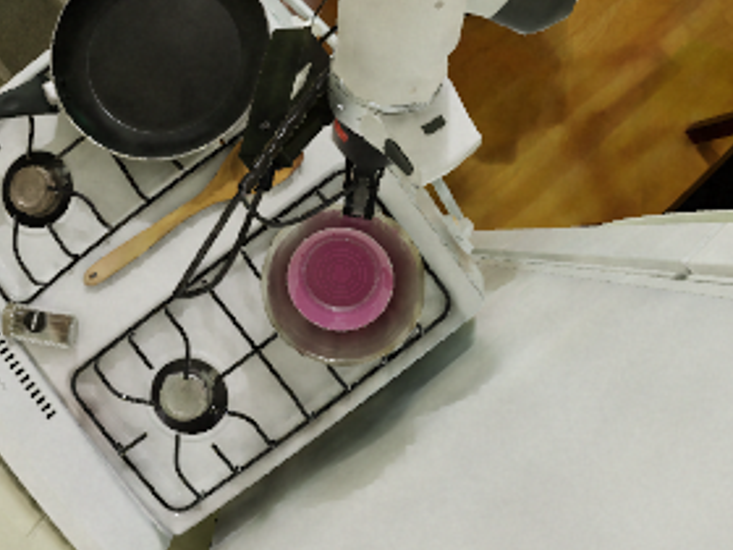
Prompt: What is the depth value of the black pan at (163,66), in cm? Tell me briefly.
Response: Estimated at 79.5 cm.

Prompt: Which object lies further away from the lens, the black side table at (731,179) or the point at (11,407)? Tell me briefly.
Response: the black side table at (731,179)

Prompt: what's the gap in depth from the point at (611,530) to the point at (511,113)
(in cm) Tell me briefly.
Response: It's 142.3 cm deeper.

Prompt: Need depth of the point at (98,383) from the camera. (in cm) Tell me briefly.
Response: 86.1 cm.

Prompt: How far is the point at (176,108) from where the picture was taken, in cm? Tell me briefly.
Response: I'd estimate 80.0 cm.

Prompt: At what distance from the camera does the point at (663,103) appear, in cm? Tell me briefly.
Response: Estimated at 189.6 cm.

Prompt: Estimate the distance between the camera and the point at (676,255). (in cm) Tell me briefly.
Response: 69.8 cm, roughly.

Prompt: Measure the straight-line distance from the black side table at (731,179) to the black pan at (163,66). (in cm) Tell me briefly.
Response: Estimated: 126.2 cm.

